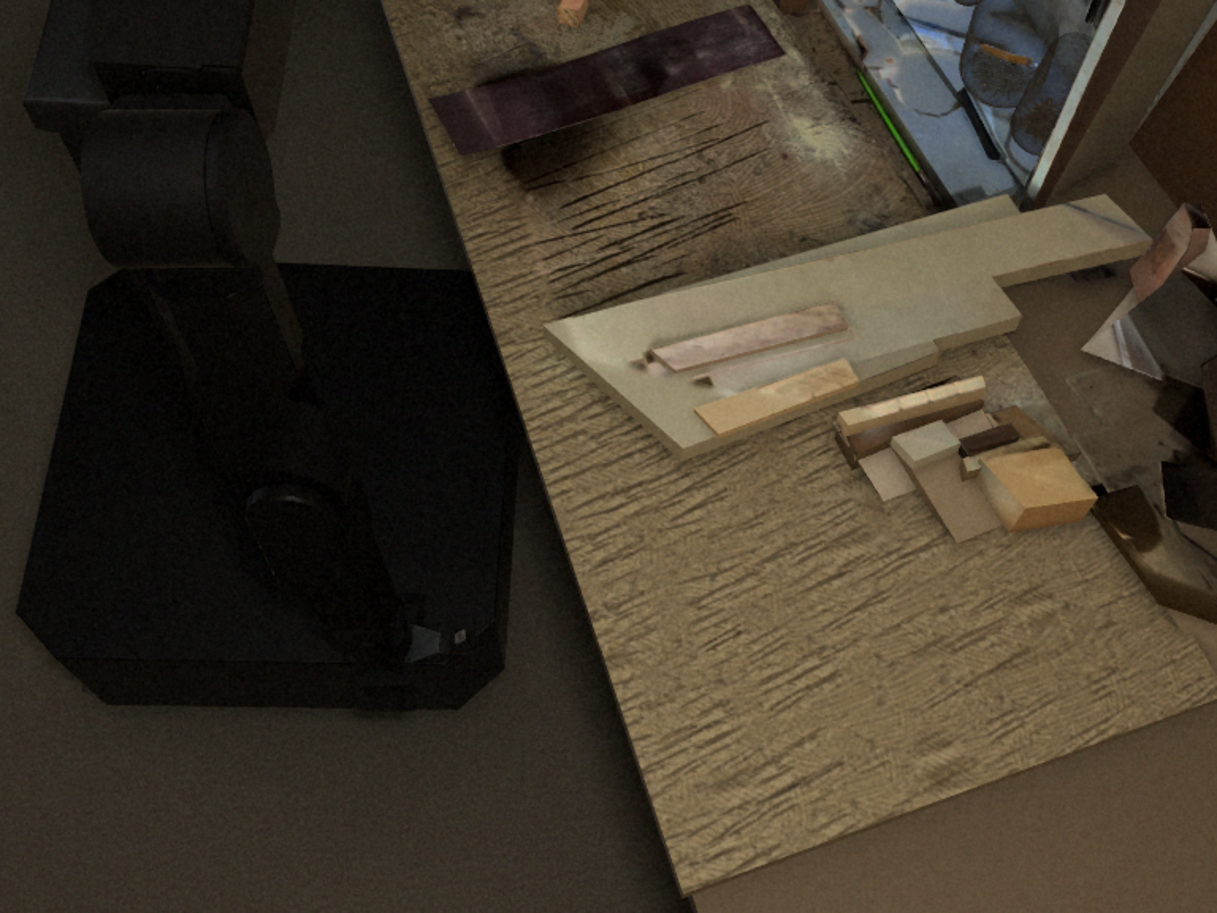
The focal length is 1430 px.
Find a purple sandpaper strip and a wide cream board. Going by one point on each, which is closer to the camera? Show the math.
Purple sandpaper strip: pixel (721, 45), depth ~ 167.8 cm
Wide cream board: pixel (942, 309), depth ~ 148.4 cm
Comparison: 148.4 < 167.8
Closer to the camera: wide cream board
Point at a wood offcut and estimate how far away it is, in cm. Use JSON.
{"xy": [949, 490], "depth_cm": 142.5}
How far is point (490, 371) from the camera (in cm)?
204.1
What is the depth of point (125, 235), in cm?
105.8
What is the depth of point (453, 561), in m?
1.911
